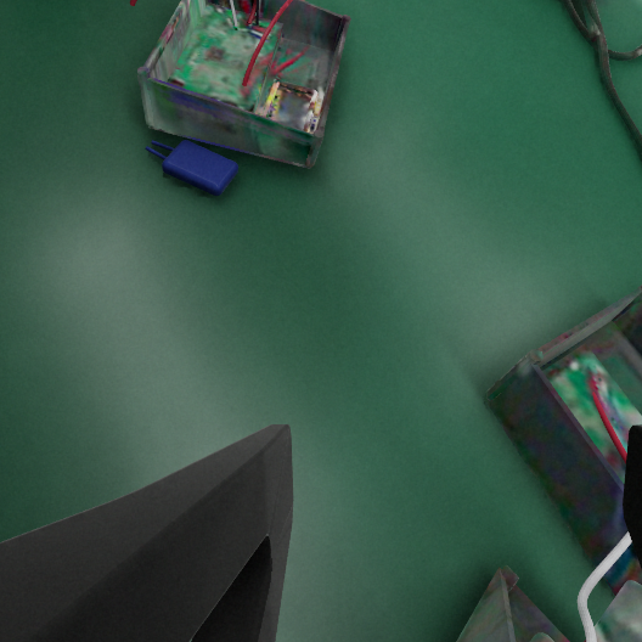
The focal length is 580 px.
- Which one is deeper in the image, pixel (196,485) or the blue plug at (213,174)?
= blue plug at (213,174)
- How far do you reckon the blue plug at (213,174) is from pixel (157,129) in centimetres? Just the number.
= 3.8
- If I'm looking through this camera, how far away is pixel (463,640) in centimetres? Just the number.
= 17.8
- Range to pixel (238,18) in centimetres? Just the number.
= 27.8
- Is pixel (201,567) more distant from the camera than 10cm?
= no
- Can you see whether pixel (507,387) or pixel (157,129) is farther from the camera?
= pixel (157,129)
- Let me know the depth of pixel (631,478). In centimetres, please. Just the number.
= 7.9
